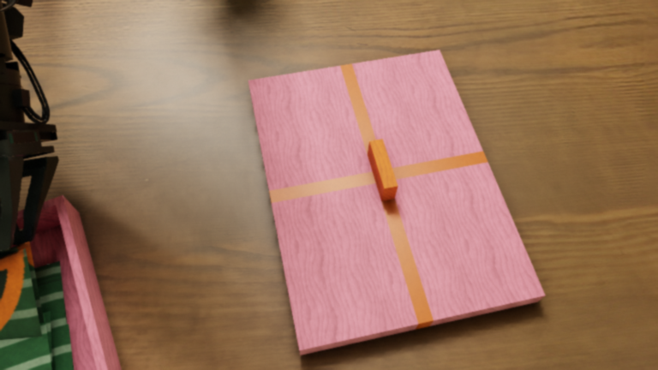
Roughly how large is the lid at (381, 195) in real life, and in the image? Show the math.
Physical size ≈ 22.9 cm
Edge pixels: (274, 217), (493, 174)
Size in the image = √((493 - 274)² + (217 - 174)²) = 223 px
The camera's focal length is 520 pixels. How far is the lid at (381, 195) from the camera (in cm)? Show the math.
Distance from the camera = focal length · physical size / size in the image = 520 · 22.9 / 223 = 53.4 cm
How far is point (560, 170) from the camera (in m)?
0.566
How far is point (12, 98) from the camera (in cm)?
42.2
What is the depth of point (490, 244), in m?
0.500
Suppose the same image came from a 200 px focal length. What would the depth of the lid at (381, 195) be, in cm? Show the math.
Distance from the camera = focal length · physical size / size in the image = 200 · 22.9 / 223 = 20.5 cm
